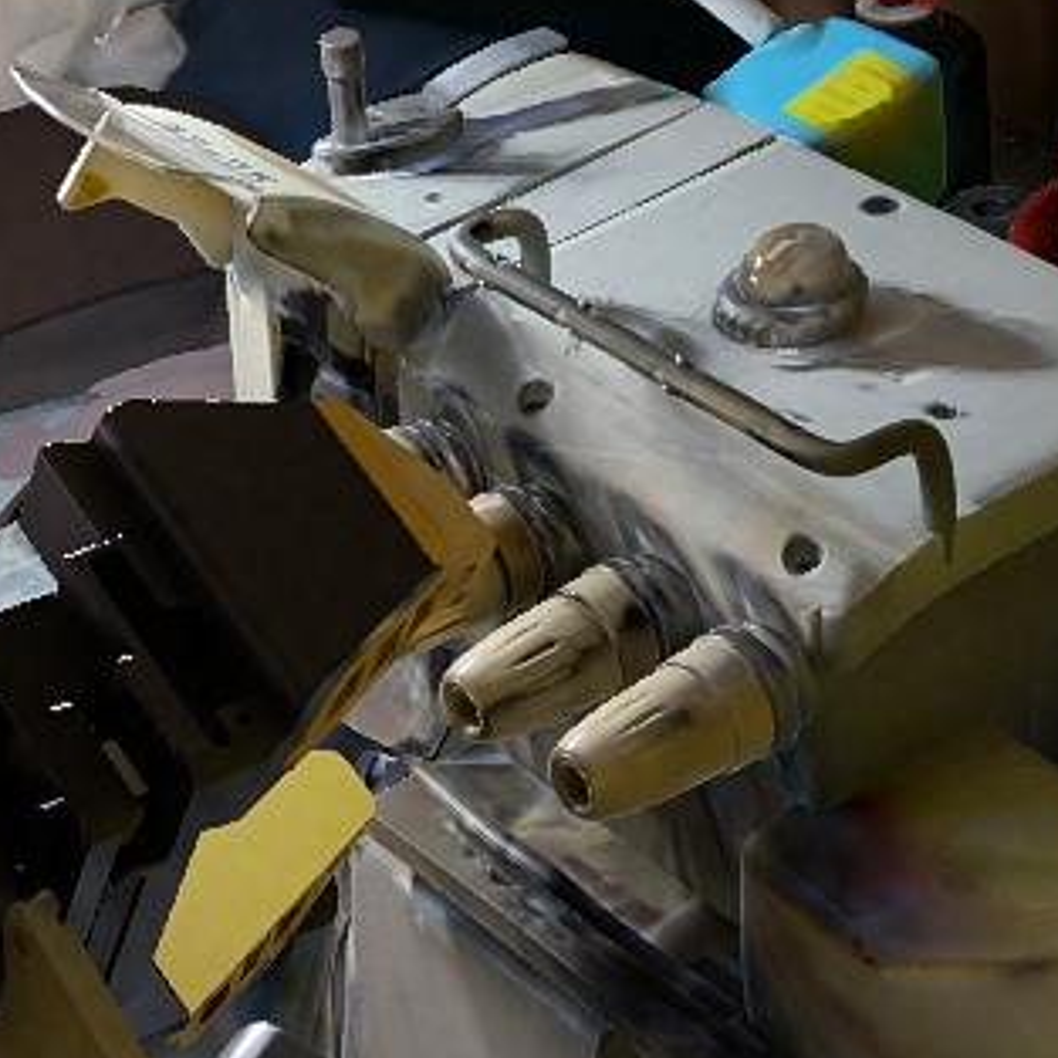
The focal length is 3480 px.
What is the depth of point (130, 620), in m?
0.537
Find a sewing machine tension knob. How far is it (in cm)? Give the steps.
Position in the image: (542, 681)
Edges: (453, 723), (641, 610)
Size in pixels = √((641 - 453)² + (723 - 610)²) = 219 px
True size ≈ 3.7 cm
Depth = focal length × true size / size in pixels = 3480 × 3.7 / 219 = 58.8 cm
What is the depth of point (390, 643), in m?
0.553
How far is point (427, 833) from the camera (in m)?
0.662
